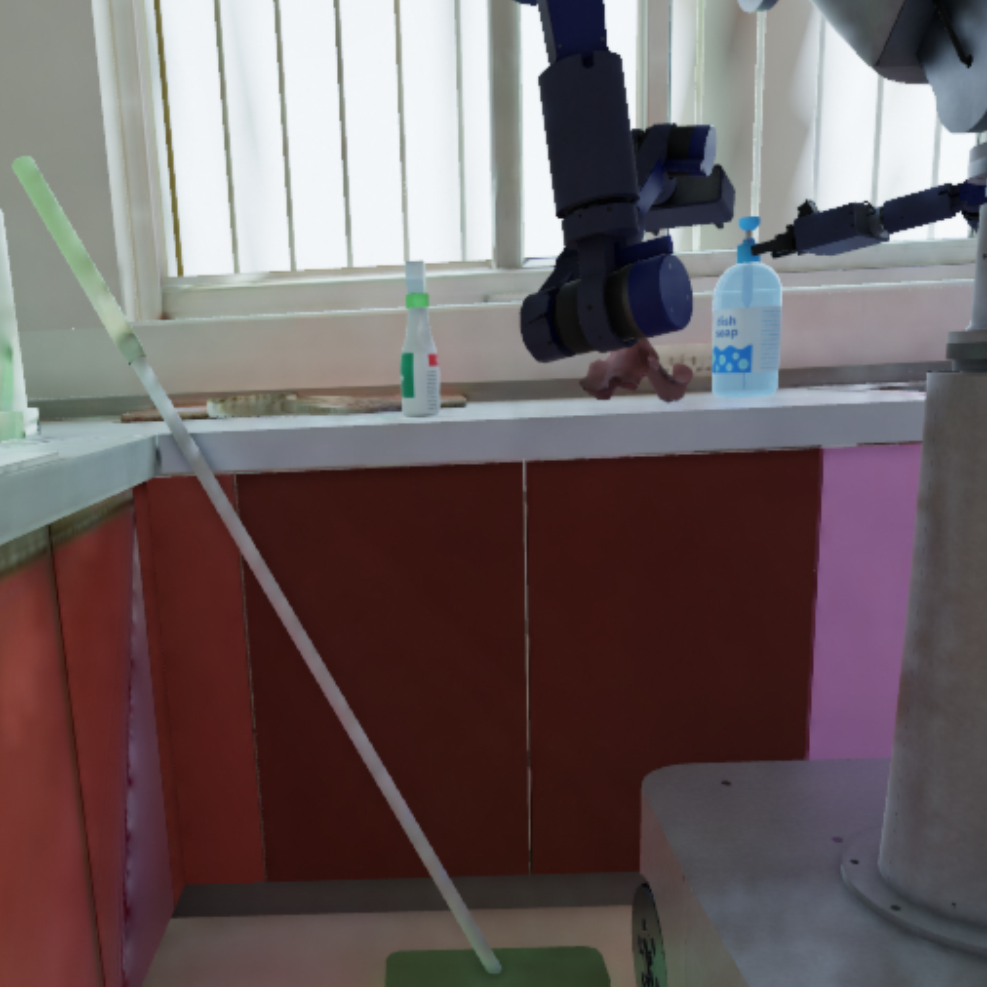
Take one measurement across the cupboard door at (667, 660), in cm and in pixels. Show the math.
Actual size ≈ 39.5 cm
Endpoints: (529, 662), (809, 658)
Size in the image = √((809 - 529)² + (662 - 658)²) = 280 px
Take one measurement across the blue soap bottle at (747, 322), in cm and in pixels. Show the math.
Actual size ≈ 27.6 cm
Endpoints: (747, 216), (747, 397)
Size in the image = 397 - 216 = 181 px
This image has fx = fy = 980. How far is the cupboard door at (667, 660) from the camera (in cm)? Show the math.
Depth = focal length × actual size / size in the image = 980 × 39.5 / 280 = 138.2 cm
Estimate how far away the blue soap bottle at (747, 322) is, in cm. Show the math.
Depth = focal length × actual size / size in the image = 980 × 27.6 / 181 = 149.4 cm
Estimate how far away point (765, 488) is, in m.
1.339
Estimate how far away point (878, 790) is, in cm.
117.8
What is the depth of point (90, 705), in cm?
109.7
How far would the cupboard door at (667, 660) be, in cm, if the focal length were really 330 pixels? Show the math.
Depth = focal length × actual size / size in the image = 330 × 39.5 / 280 = 46.6 cm
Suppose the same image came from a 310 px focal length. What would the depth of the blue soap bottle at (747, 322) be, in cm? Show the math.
Depth = focal length × actual size / size in the image = 310 × 27.6 / 181 = 47.3 cm
